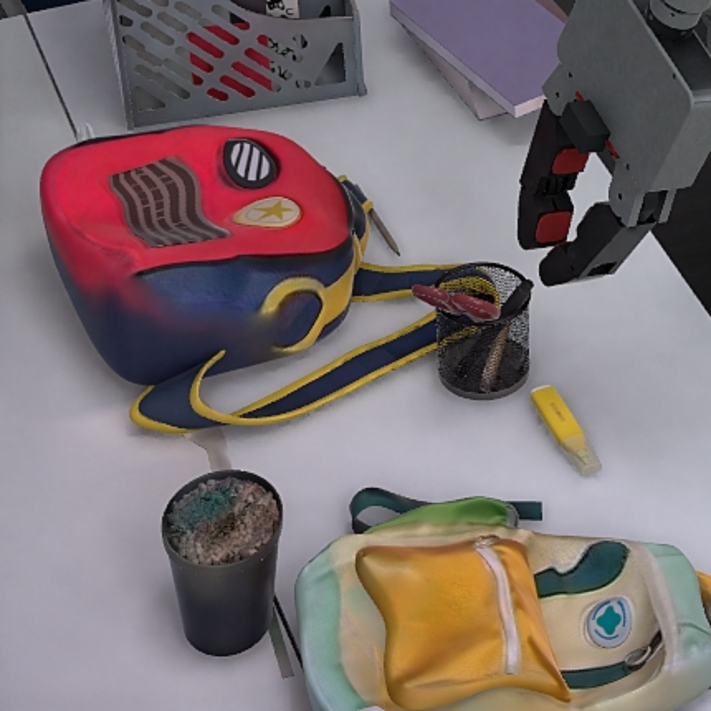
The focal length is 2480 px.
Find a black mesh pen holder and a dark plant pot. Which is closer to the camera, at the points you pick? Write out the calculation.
Black mesh pen holder: pixel (515, 379), depth ~ 230.6 cm
Dark plant pot: pixel (229, 524), depth ~ 203.6 cm
Compare the depths: 203.6 < 230.6
Closer: dark plant pot
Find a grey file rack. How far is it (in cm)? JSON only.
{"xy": [336, 14], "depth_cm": 270.5}
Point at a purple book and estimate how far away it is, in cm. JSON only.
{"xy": [523, 58], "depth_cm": 263.4}
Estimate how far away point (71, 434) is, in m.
2.278
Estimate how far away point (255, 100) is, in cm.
266.0
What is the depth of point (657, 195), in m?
2.086
